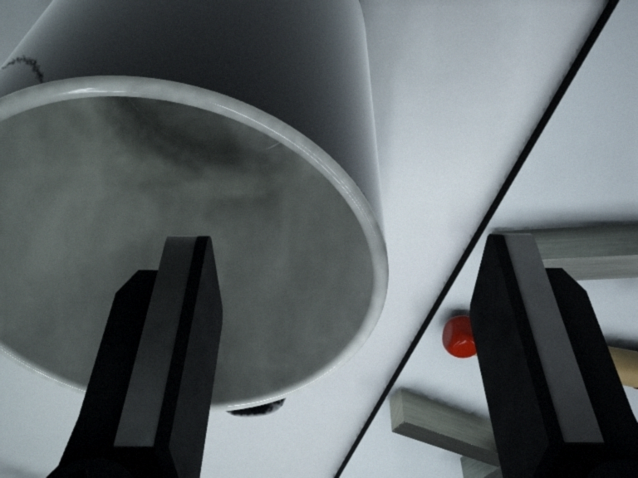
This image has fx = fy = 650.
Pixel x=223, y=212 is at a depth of 18.9 centimeters.
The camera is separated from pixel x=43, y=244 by 14.7 centimeters.
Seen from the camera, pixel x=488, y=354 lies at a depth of 10.2 centimeters.
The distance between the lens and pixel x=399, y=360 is 28.5 centimeters.
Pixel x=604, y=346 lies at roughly 8.9 centimeters from the camera.
